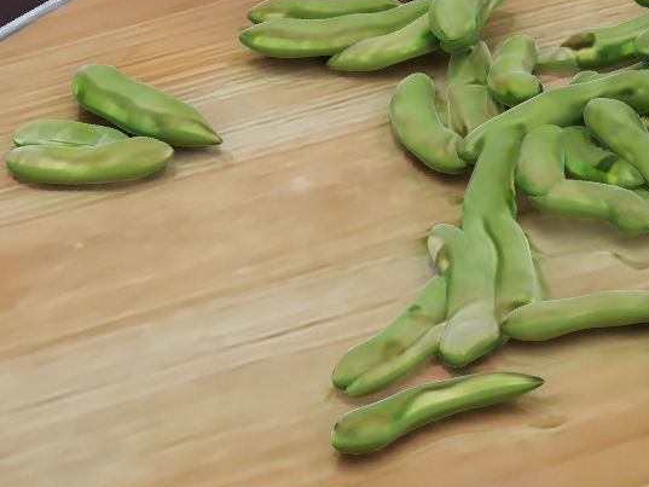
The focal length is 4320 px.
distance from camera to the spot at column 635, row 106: 1.17 m.
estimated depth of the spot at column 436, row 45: 1.23 m.
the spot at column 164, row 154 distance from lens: 1.19 m.
